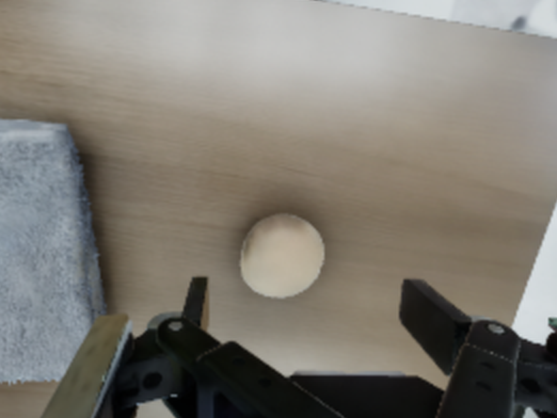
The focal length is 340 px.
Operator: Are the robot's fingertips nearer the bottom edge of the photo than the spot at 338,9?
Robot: Yes.
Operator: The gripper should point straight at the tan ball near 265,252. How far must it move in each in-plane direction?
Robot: I'd say 1.4 centimeters left and 0.5 centimeters up.
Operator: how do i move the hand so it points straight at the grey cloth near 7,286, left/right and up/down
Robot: 17.8 centimeters left and 2.5 centimeters down should do it.
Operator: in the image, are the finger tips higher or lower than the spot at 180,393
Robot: In the image, the finger tips appear higher than the spot at 180,393.
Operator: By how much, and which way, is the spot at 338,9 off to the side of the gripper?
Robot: Best guess: 2.7 centimeters right.
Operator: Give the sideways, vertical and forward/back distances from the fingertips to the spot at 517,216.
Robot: Roughly 15.2 centimeters right, 1.8 centimeters up and 6.3 centimeters forward.
